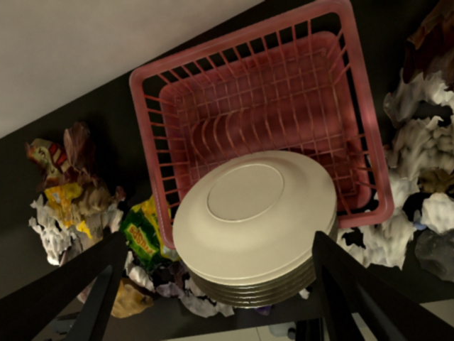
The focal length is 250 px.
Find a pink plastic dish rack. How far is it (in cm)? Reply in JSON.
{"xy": [370, 133], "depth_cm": 32.9}
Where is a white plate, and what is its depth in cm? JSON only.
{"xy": [255, 226], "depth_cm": 30.9}
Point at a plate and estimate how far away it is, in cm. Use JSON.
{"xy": [230, 304], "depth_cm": 30.7}
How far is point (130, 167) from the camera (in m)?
0.574
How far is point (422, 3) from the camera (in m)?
0.405
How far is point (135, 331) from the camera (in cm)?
59.2
